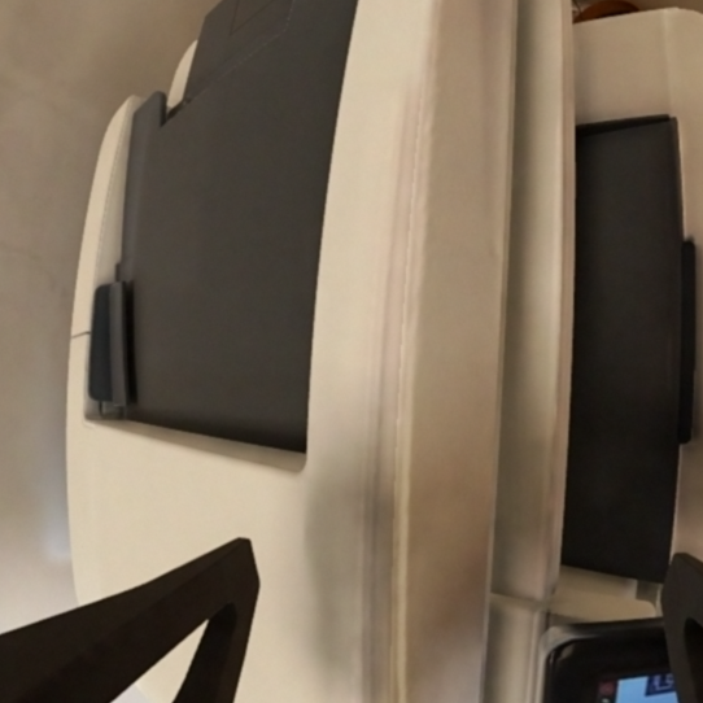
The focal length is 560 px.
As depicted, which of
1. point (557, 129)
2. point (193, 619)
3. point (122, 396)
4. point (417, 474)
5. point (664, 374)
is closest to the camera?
point (193, 619)

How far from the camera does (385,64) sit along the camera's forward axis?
134 millimetres

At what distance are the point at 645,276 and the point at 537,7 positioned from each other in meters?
0.128

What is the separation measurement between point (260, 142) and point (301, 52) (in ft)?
0.125

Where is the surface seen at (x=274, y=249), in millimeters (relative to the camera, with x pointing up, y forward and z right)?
(36, 200, -28)

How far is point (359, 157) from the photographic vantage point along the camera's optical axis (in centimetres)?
13.6

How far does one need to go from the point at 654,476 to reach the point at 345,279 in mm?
163

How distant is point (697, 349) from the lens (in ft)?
0.669

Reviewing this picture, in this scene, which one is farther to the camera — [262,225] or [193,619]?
[262,225]

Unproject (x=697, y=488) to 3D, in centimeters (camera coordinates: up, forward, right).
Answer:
(-5.6, 19.6, 14.2)

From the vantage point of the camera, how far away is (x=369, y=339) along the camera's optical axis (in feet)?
0.413

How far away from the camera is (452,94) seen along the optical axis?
13.2cm

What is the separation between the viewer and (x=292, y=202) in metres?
0.192

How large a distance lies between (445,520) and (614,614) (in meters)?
0.082

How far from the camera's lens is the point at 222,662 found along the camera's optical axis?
0.097 metres

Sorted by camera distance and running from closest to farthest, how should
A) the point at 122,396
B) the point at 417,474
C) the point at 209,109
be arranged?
the point at 417,474 → the point at 209,109 → the point at 122,396

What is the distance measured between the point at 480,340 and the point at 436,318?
18mm

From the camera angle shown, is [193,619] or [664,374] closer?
[193,619]

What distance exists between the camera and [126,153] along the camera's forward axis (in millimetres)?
330

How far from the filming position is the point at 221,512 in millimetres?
171

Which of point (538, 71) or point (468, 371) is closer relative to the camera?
point (468, 371)

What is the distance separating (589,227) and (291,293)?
0.147 meters

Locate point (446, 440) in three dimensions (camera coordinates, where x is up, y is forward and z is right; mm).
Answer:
(-21, 129, 22)
